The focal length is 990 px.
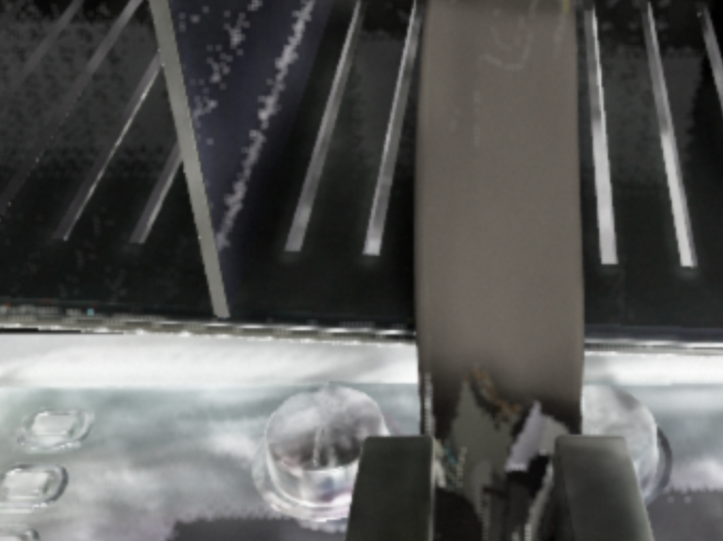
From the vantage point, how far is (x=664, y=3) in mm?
175

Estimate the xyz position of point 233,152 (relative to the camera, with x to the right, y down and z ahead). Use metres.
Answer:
(-0.014, -0.014, 0.118)

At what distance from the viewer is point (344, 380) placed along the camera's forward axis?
0.764 feet

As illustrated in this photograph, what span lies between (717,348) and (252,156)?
6.1 centimetres

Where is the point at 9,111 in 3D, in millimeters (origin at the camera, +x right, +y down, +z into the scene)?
(-52, -23, 156)

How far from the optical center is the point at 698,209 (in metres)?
0.128

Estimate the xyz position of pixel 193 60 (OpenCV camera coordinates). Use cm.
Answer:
(-1.6, -2.1, 10.2)

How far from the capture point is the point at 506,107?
123 millimetres

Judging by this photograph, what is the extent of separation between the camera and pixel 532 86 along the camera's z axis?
0.408 feet

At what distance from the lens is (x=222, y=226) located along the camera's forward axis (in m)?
0.114

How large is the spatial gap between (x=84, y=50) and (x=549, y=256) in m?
0.094

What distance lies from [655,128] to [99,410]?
15.0cm

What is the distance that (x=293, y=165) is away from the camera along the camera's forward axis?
14.1 cm

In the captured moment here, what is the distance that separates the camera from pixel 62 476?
222mm

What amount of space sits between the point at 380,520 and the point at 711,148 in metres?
0.082

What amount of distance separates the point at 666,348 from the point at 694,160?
0.038m

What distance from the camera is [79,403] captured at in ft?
0.789
